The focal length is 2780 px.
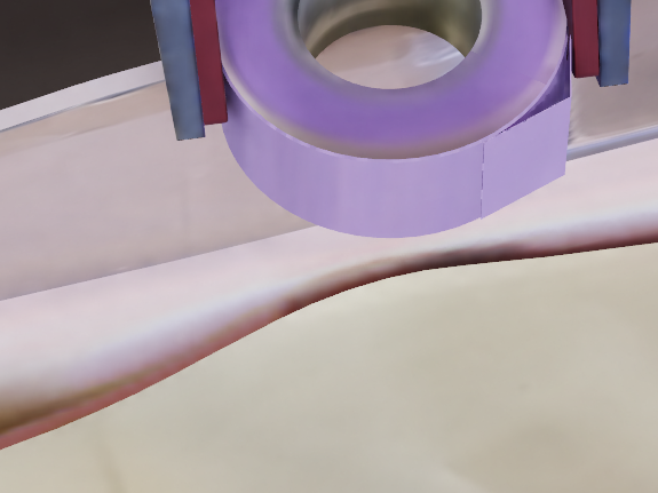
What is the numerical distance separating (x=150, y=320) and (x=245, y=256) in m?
0.023

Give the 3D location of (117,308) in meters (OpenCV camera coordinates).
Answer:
(-0.037, 0.011, 0.484)

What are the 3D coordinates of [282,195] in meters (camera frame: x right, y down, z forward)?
(-0.006, -0.006, 0.345)

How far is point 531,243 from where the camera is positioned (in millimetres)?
497

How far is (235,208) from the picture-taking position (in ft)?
1.465

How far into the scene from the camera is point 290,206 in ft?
1.134

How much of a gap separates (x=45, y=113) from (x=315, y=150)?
0.198ft

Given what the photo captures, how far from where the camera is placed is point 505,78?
1.105 ft

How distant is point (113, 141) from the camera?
1.329ft

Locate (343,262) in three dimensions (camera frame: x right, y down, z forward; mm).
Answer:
(3, 3, 488)

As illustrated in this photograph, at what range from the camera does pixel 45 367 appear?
494 millimetres

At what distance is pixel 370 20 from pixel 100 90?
0.136ft

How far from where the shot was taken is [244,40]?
1.118 ft

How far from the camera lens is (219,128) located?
41.2cm

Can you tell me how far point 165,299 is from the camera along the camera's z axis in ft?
1.591
